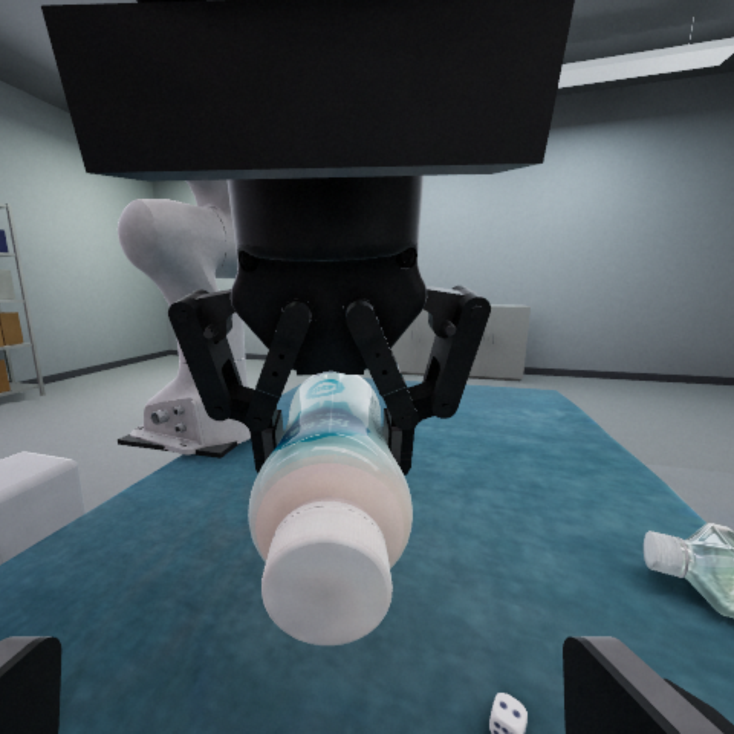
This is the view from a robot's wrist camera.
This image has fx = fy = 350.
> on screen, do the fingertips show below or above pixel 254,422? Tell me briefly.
In the 2D image, the fingertips are below pixel 254,422.
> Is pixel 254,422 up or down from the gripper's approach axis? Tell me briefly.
Go up.
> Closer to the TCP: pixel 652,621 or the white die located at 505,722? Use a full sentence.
Between pixel 652,621 and the white die located at 505,722, the closer to the fingers is the white die located at 505,722.
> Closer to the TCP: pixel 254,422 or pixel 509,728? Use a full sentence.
Between pixel 254,422 and pixel 509,728, the closer to the fingers is pixel 254,422.
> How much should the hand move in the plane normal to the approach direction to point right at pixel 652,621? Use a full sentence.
It's 25.6 cm to the right and 13.7 cm down in the gripper's frame.
